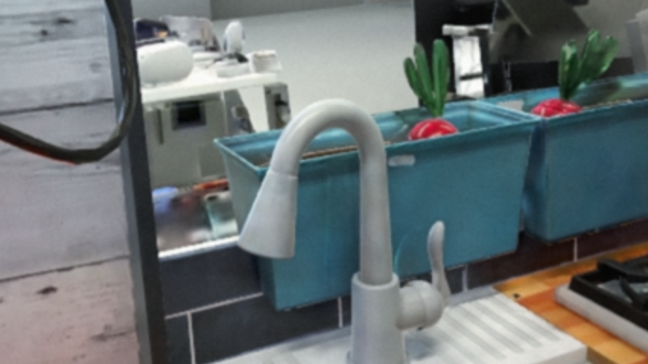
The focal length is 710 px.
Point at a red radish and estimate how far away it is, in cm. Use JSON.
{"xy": [440, 55], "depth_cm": 63.1}
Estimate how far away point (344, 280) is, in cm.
56.5
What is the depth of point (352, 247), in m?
0.561
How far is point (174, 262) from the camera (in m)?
0.542
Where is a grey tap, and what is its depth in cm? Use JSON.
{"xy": [260, 235], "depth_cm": 45.5}
